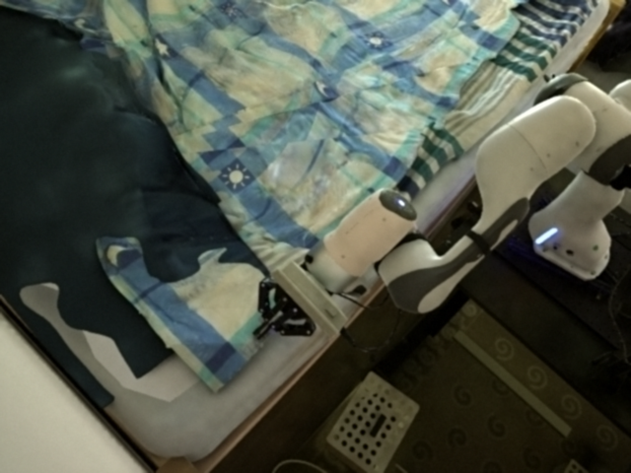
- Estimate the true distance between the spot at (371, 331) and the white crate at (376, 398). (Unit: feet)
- 1.2 ft
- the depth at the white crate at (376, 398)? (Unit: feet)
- 6.2 ft
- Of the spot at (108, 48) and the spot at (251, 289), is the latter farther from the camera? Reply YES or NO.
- NO
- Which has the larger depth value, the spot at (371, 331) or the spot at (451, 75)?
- the spot at (371, 331)
